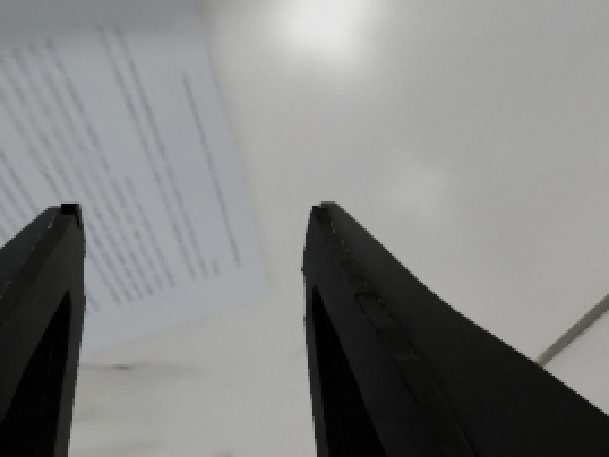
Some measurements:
Input: Is pixel (336, 259) nearer to the camera than pixel (32, 57), or the other way round? Return JSON.
Output: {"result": "pixel (336, 259)"}
Input: Camera-to-white printed paper near (12, 28) range, in millimetres? Return JSON.
Output: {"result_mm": 168}
Input: From the camera, how far is pixel (270, 351), in millimetres? Return JSON.
Output: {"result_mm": 367}
Input: Camera-to-pixel (234, 372) range, in millimetres? Return JSON.
Output: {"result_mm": 372}
